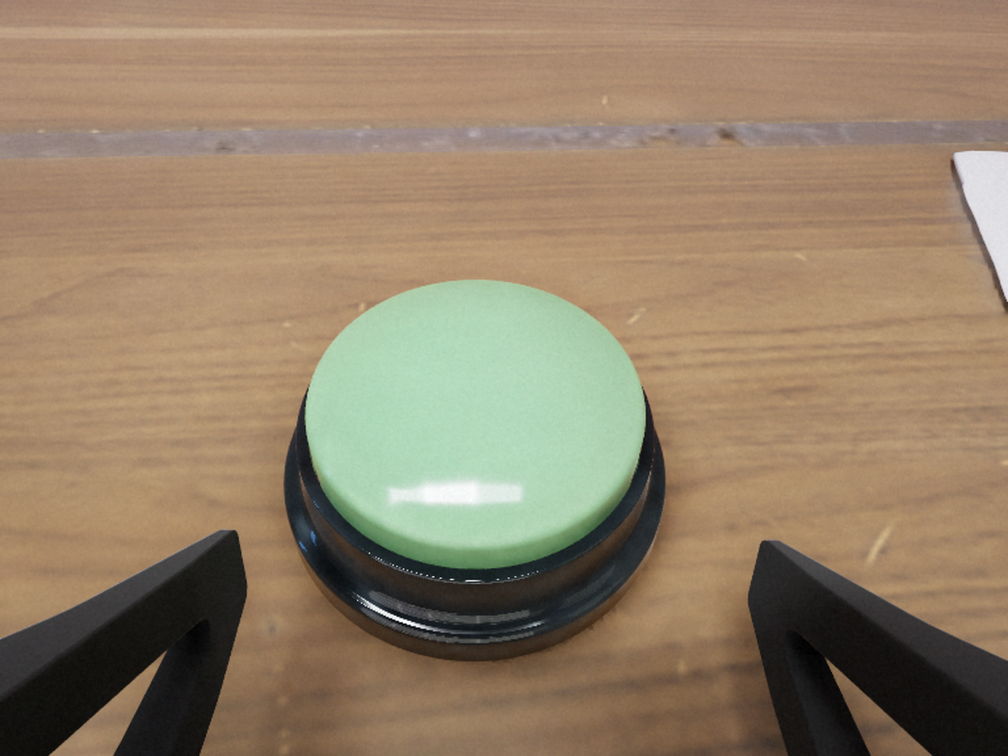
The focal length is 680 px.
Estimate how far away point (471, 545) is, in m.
0.119
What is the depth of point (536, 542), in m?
0.121
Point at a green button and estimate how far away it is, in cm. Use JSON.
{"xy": [512, 502], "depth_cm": 12.0}
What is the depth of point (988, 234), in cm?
23.2
